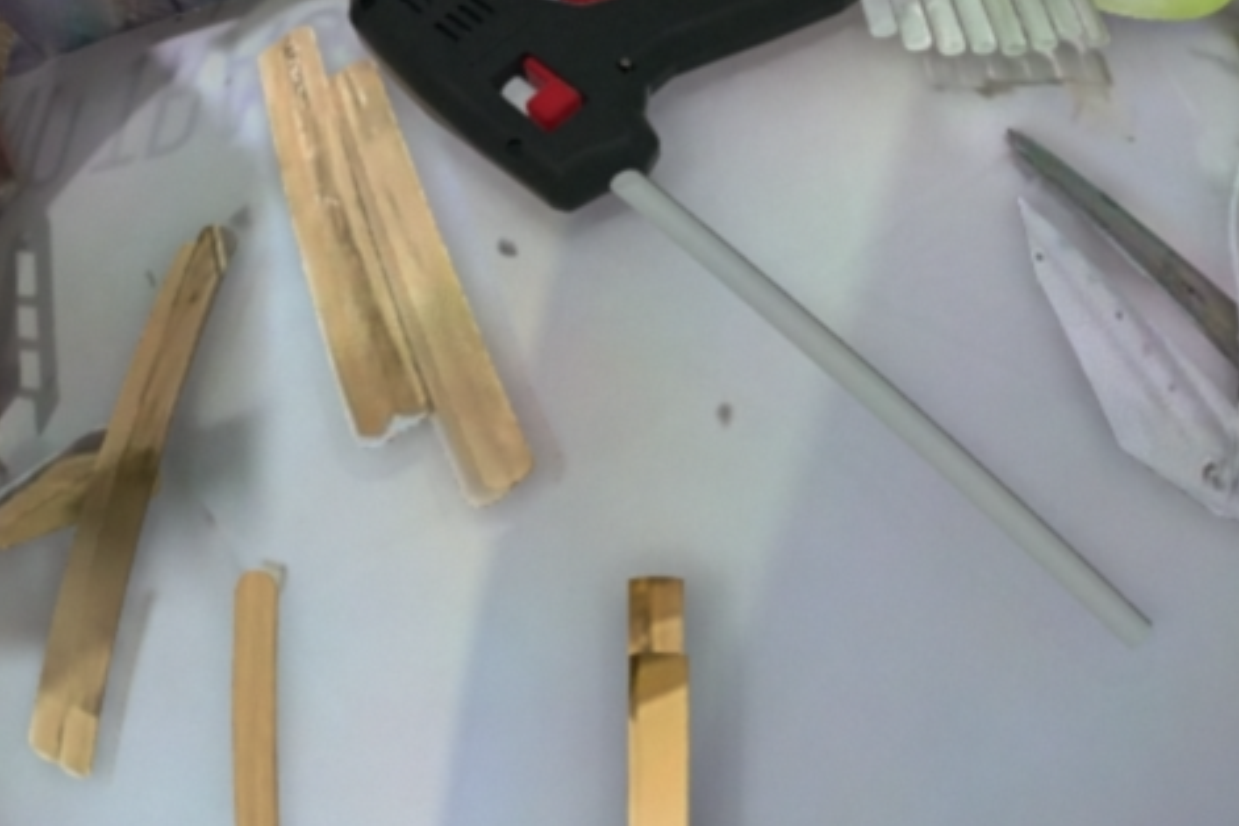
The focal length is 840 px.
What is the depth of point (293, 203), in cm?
18.8
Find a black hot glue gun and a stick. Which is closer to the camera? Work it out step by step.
Black hot glue gun: pixel (493, 43), depth ~ 17.7 cm
Stick: pixel (648, 608), depth ~ 14.8 cm
Comparison: 14.8 < 17.7
Answer: stick
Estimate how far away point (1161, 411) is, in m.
0.172
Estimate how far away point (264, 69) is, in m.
0.201
